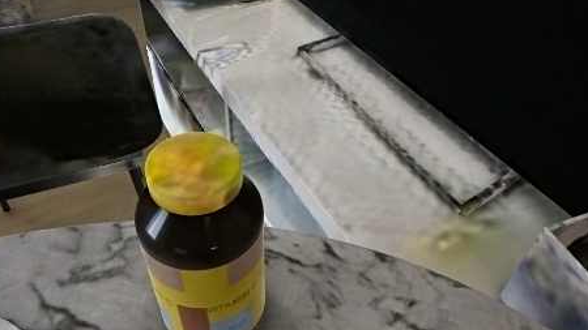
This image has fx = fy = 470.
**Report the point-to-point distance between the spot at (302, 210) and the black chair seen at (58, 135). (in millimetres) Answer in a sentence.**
In the real scene, the spot at (302, 210) and the black chair seen at (58, 135) are separated by 438 mm, point to point.

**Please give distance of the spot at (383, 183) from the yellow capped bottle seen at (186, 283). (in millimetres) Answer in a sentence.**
The spot at (383, 183) and the yellow capped bottle seen at (186, 283) are 446 mm apart.

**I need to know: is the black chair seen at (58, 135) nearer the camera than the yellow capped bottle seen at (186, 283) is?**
no

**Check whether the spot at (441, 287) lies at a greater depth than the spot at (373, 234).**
no

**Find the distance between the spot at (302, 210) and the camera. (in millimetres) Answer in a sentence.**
The distance from the camera to the spot at (302, 210) is 913 mm.

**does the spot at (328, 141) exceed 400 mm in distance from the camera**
yes

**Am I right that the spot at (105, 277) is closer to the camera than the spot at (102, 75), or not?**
yes

